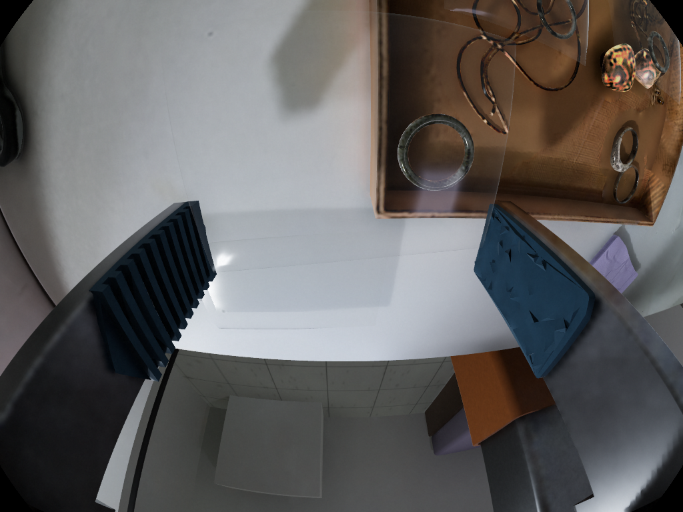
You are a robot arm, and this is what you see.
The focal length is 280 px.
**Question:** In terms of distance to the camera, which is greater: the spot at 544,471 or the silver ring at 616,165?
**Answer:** spot at 544,471

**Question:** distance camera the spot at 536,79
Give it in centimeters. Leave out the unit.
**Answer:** 6.3

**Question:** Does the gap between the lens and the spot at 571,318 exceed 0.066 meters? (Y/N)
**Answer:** N.

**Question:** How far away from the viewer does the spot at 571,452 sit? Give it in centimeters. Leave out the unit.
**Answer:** 17.7

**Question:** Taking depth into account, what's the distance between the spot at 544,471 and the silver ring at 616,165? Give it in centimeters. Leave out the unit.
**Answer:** 29.9

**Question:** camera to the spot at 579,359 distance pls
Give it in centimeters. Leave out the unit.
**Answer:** 3.4

